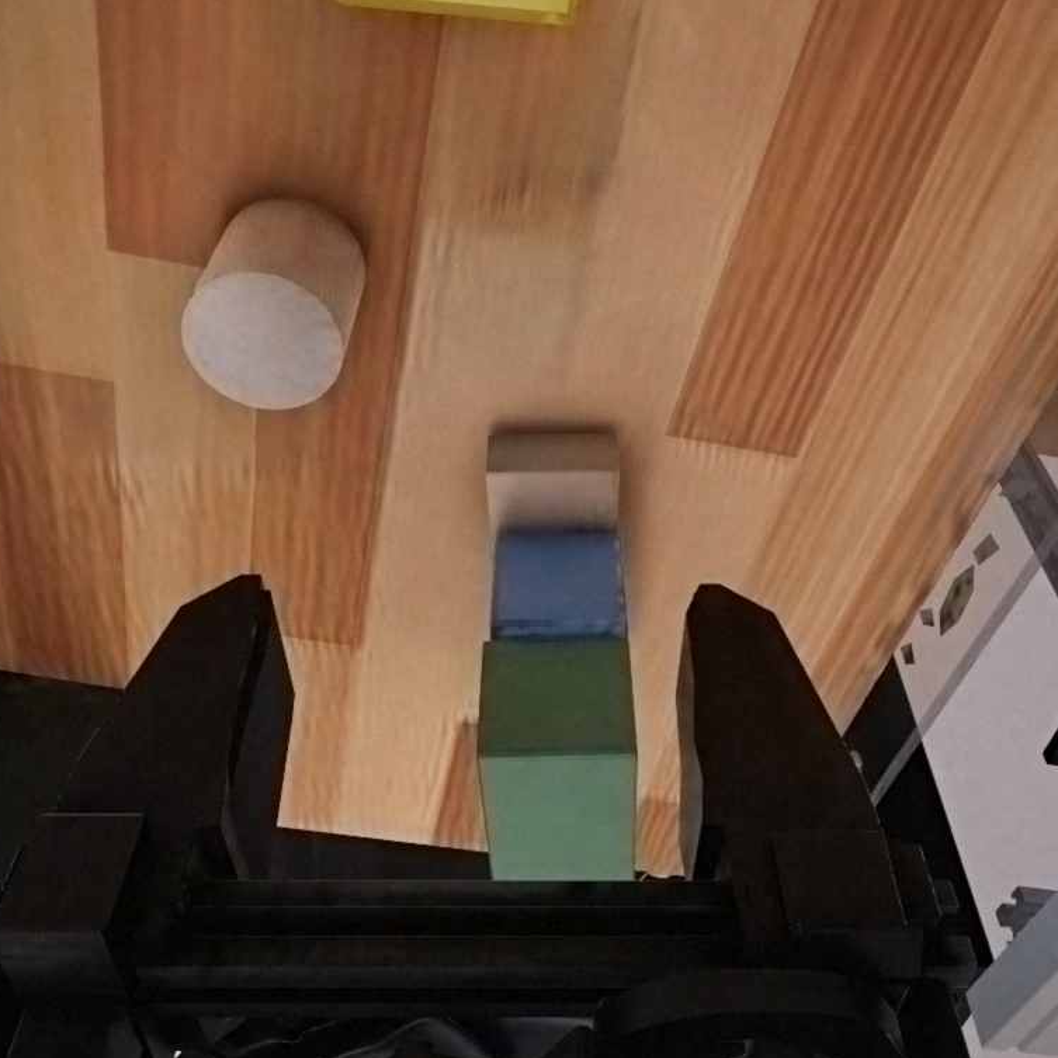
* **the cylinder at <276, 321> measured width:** 0.03 metres
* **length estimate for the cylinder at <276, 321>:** 0.04 metres
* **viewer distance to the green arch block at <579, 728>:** 0.20 metres
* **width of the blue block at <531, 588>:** 0.03 metres
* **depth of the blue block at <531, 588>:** 0.22 metres
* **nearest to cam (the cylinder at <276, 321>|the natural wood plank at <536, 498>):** the cylinder
